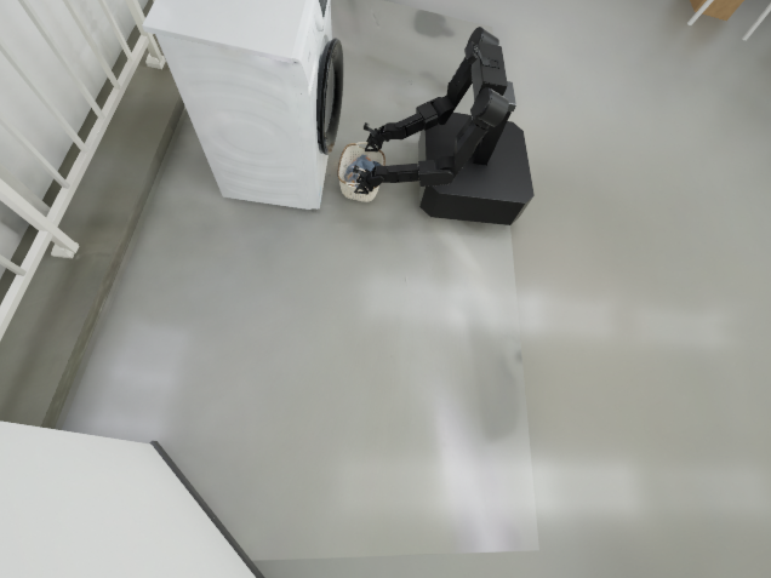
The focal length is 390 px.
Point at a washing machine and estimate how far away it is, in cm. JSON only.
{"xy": [262, 139], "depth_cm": 162.7}
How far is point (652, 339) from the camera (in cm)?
222.1
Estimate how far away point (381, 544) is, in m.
1.541
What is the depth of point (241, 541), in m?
1.450
